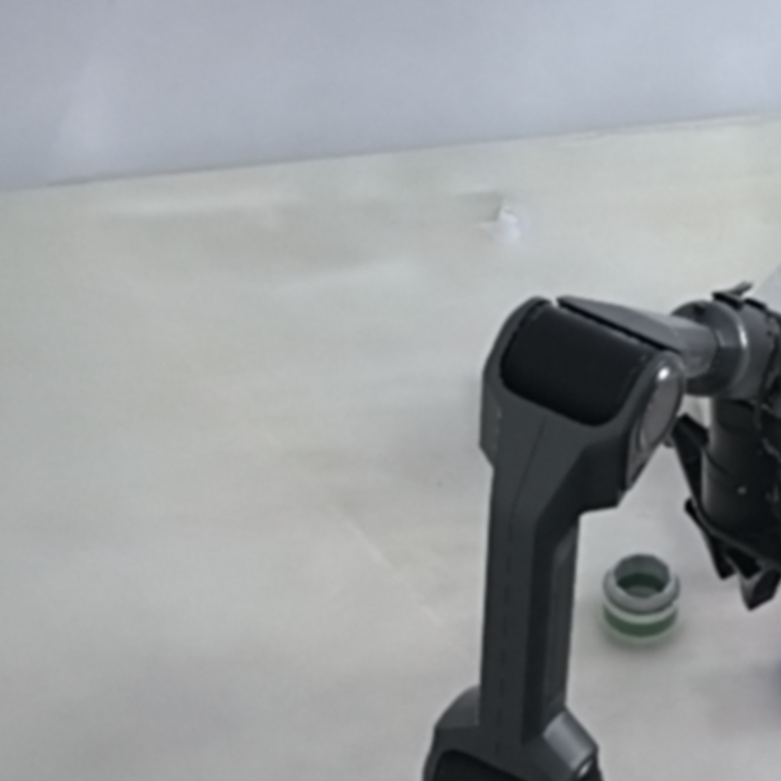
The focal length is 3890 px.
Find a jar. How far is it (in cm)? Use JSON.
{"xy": [625, 610], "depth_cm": 257.9}
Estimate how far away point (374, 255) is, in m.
2.822
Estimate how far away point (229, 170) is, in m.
2.870
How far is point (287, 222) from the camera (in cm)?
283.9
